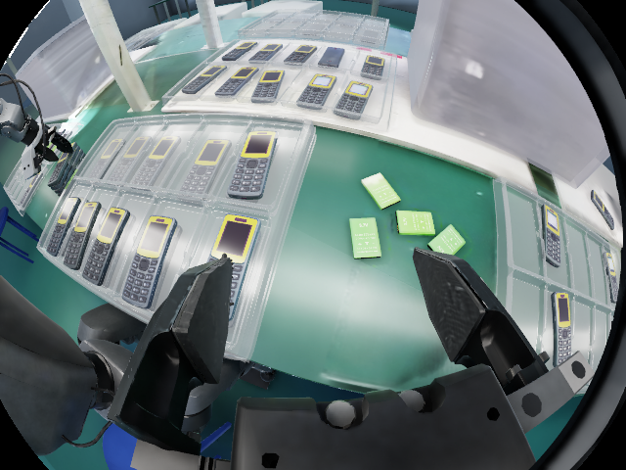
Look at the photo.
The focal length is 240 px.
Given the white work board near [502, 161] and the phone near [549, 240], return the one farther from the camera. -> the white work board
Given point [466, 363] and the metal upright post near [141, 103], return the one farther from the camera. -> the metal upright post near [141, 103]
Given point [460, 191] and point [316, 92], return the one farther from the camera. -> point [316, 92]
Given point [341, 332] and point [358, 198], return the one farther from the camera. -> point [358, 198]
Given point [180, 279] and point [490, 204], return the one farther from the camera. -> point [490, 204]
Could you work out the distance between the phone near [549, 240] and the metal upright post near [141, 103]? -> 90.6 cm
